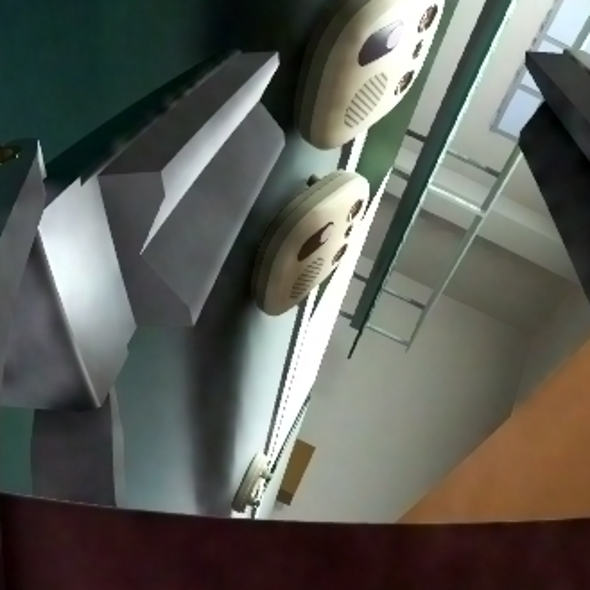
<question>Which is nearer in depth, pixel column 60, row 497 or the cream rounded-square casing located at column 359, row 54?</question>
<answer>I'd say pixel column 60, row 497.</answer>
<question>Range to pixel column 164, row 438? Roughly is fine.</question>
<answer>38cm or so.</answer>
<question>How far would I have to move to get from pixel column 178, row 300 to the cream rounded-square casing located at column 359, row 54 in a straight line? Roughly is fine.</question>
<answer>Just about 25cm.</answer>
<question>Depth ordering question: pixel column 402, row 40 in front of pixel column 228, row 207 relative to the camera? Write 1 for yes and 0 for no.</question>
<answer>0</answer>
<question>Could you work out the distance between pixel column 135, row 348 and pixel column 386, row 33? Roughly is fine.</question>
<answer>Close to 20cm.</answer>
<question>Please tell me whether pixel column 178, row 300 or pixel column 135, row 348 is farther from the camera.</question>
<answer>pixel column 135, row 348</answer>
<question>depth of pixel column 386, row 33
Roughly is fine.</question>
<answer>Pixel column 386, row 33 sits about 29cm away.</answer>
